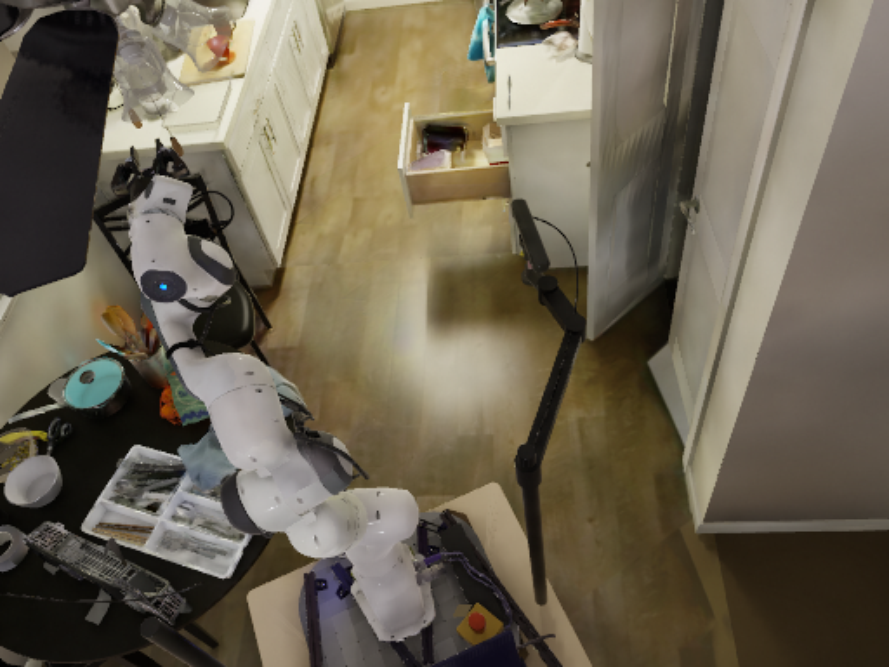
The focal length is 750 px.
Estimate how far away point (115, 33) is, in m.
1.078
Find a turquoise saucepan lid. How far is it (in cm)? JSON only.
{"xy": [105, 372], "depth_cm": 241.5}
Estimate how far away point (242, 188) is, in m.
3.225
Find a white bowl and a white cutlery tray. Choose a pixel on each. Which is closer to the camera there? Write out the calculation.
White bowl: pixel (26, 488), depth ≈ 229.1 cm
White cutlery tray: pixel (223, 568), depth ≈ 205.7 cm
Depths: 205.7 < 229.1
Closer to the camera: white cutlery tray
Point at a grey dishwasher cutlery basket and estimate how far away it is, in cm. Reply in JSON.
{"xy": [91, 563], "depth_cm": 202.6}
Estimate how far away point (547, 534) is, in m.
2.753
